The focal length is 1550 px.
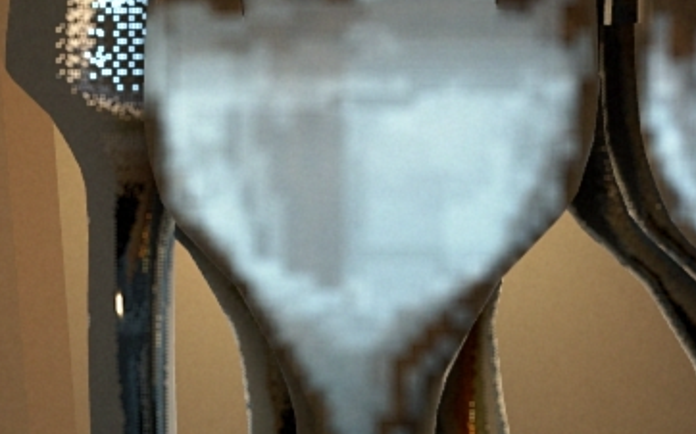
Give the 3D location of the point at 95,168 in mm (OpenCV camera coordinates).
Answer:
(-16, -3, 99)

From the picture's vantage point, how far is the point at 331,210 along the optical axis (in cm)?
8.3

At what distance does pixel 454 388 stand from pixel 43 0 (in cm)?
3.7

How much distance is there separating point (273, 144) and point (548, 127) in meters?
0.015

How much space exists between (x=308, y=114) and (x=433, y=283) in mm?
12

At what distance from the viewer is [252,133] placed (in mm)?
84

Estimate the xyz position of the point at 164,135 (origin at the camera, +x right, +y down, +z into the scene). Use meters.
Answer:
(-0.010, -0.004, 0.084)

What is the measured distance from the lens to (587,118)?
8.3 cm

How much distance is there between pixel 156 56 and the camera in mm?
85

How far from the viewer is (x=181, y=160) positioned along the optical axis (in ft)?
0.275

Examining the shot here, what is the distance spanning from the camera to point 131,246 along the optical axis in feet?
0.321

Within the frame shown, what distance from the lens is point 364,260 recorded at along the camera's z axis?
8.2 centimetres

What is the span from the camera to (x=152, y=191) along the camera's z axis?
0.322ft

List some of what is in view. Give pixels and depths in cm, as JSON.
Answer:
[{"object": "fork", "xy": [439, 152], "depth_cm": 8.3}]

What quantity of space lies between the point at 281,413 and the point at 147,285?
0.012m
